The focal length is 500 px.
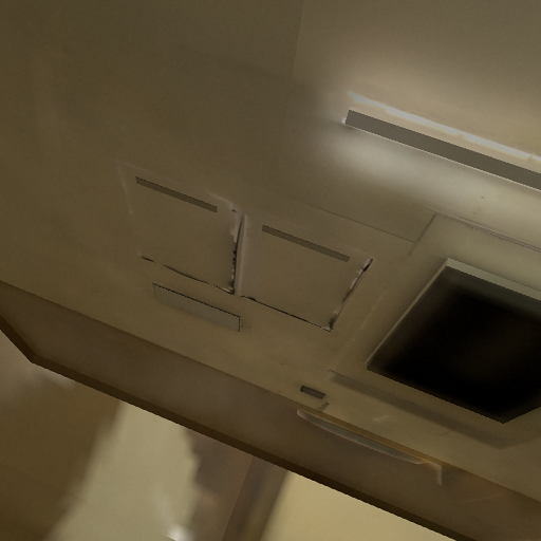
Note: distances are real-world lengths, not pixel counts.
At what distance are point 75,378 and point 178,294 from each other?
4.628 ft

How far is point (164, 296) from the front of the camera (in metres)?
1.163

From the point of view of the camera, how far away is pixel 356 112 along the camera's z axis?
53.8 centimetres

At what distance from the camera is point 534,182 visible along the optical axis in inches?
20.83

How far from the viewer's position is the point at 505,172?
1.746ft

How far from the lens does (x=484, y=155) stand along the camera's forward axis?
52.5 centimetres

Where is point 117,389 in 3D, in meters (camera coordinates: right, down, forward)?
(-0.696, 0.542, 2.272)

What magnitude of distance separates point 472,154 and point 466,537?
210.3cm

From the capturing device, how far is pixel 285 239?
79.3cm

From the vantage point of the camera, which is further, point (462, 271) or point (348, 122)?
point (462, 271)

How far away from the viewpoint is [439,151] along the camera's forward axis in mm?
541

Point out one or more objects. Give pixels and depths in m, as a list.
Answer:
- flat strip (264,228): 0.790 m
- wall light bar (390,128): 0.539 m

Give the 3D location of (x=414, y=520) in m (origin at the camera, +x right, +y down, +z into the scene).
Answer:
(0.613, 1.062, 2.118)

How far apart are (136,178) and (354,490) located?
6.018 feet

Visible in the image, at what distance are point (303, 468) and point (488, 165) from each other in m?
1.917

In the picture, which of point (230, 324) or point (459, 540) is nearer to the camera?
point (230, 324)

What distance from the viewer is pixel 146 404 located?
2251mm
